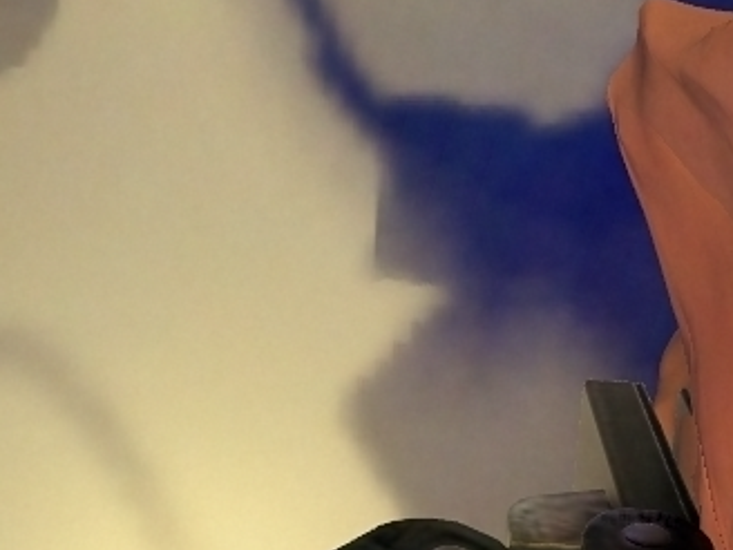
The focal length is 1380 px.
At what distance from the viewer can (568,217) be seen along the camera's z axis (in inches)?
9.62

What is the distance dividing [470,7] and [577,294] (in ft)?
0.179

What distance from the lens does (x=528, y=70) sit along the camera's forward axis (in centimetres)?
24.4

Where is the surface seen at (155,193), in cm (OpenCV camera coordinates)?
(-3.8, -1.5, 24.6)

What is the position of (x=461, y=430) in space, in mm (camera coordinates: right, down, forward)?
(17, 28, 246)

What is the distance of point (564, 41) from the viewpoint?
9.60 inches

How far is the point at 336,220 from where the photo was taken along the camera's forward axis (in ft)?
0.806

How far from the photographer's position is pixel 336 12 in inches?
9.64

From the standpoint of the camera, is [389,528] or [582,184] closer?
[389,528]

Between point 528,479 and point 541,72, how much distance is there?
7.2cm

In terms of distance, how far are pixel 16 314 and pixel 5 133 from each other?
0.032 metres

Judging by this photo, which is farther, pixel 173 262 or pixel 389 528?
pixel 173 262

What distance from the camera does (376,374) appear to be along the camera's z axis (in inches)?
9.68

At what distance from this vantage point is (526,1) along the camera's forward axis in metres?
0.244

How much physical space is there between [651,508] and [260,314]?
4.81 inches

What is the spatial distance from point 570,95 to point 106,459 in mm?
105

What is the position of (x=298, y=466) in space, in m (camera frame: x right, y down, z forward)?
(-0.012, 0.034, 0.247)

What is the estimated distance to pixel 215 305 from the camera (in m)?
0.247

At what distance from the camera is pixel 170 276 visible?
0.247 meters

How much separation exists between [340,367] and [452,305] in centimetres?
2.3
